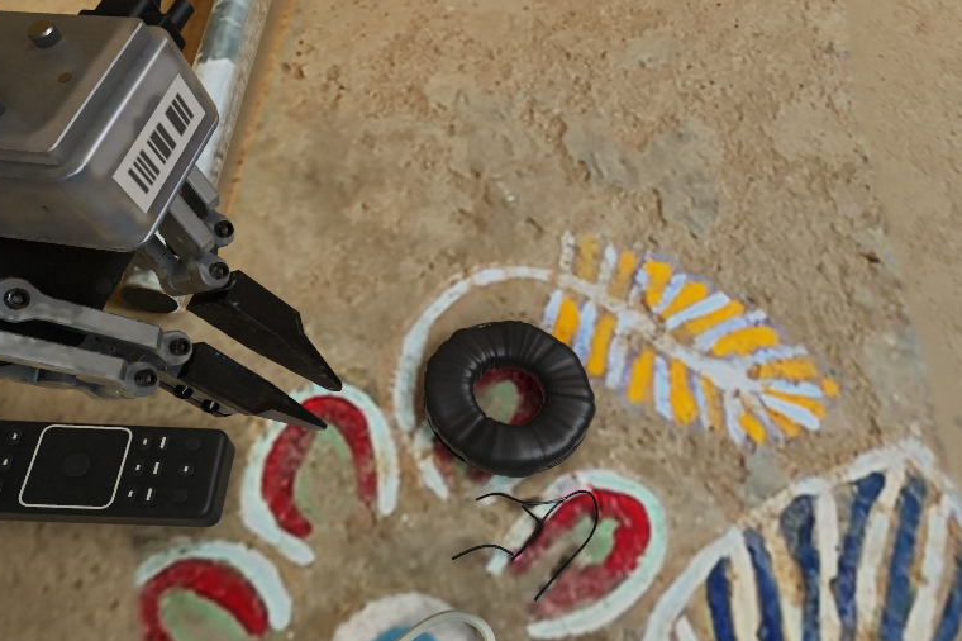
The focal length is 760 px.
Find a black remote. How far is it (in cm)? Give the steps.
Location: (5, 474)
Edge pixels: (66, 523), (70, 423)
Size in the image = √((70 − 66)² + (523 − 423)²) = 100 px
Actual size ≈ 4.5 cm
Depth = focal length × actual size / size in the image = 760 × 4.5 / 100 = 34.2 cm
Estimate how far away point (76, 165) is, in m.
0.137
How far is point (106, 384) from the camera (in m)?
0.205
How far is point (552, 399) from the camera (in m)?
0.378
